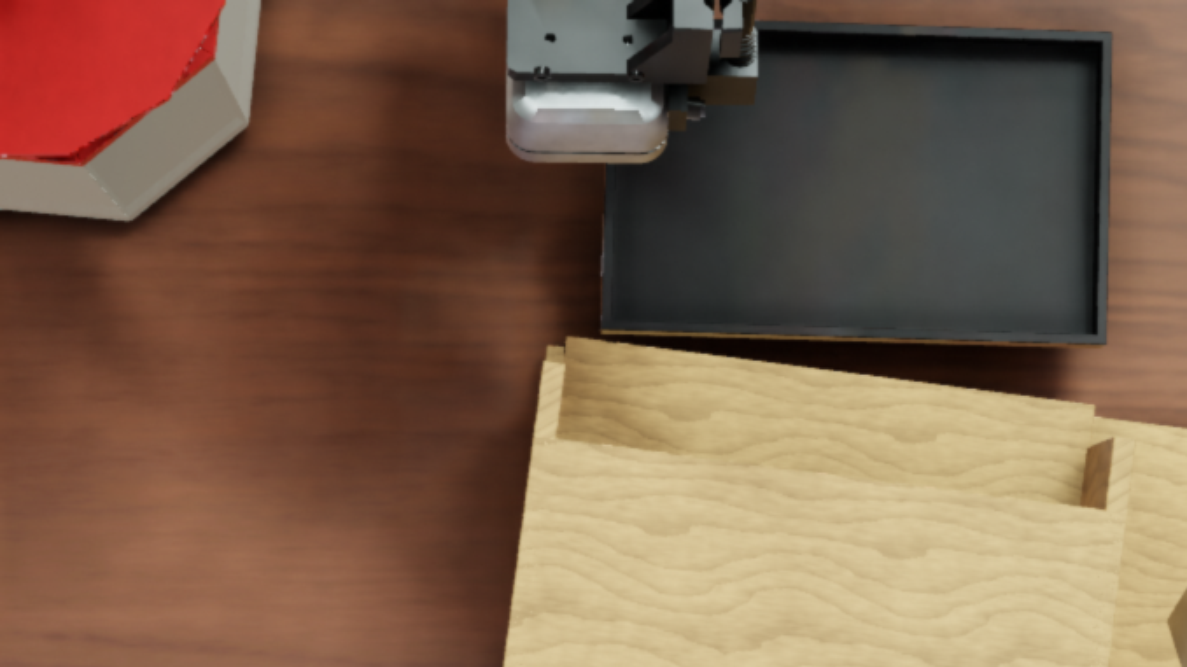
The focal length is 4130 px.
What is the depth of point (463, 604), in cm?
119.9
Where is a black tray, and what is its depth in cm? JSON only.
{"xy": [844, 119], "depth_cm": 118.5}
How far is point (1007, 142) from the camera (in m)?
1.19
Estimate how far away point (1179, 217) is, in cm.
121.4
